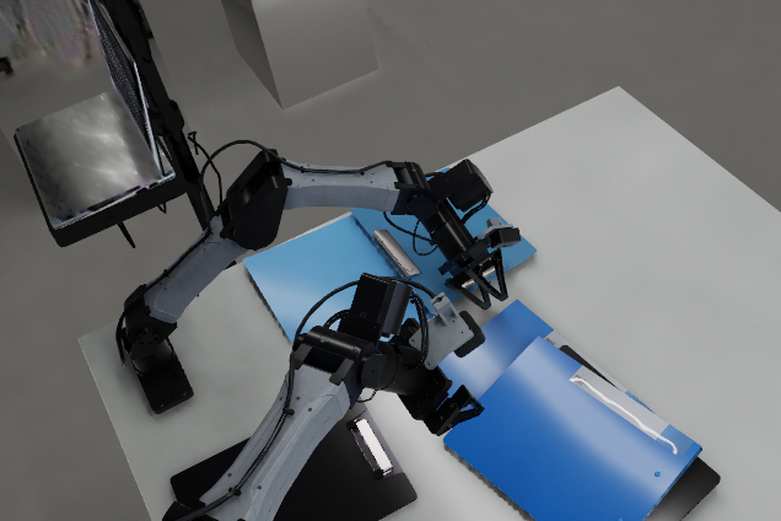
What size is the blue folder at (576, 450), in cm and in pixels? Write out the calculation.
Real size ≈ 30.4 cm
Edges: (493, 382), (651, 511)
Apparent size = √((651 − 493)² + (511 − 382)²) = 204 px
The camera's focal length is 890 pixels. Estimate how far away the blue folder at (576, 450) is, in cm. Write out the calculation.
Distance from the camera = focal length × real size / apparent size = 890 × 30.4 / 204 = 132.6 cm
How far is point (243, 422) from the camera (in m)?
1.43
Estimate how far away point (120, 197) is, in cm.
161.2
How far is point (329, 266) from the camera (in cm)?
163.2
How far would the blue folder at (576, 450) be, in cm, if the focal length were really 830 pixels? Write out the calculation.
Distance from the camera = focal length × real size / apparent size = 830 × 30.4 / 204 = 123.7 cm
